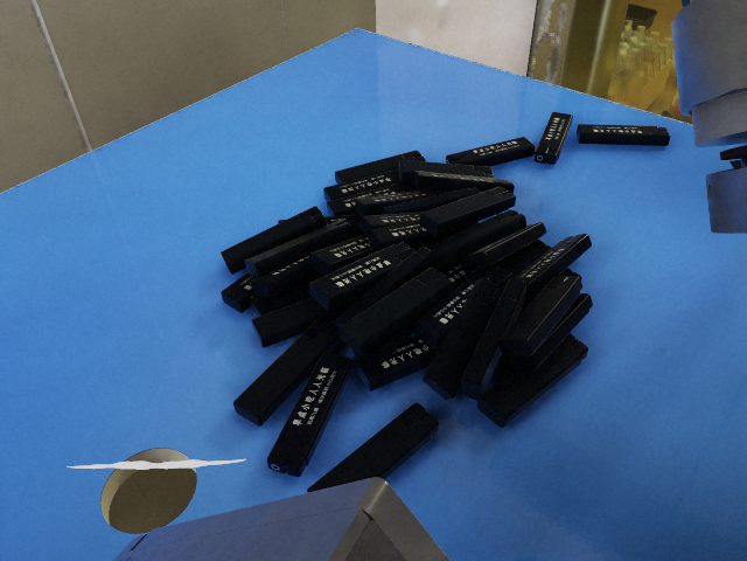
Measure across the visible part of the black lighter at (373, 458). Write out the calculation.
True span ≈ 2.1 cm
Edge pixels: (362, 444), (388, 476)
Apparent span = √((388 − 362)² + (476 − 444)²) = 41 px
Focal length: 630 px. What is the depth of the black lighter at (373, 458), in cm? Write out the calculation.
Depth = focal length × true span / apparent span = 630 × 2.1 / 41 = 32.3 cm
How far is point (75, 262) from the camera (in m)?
0.47
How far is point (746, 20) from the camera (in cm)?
16.4
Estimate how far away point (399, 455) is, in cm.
32.6
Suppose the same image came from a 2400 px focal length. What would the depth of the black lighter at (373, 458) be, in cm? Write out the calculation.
Depth = focal length × true span / apparent span = 2400 × 2.1 / 41 = 122.9 cm
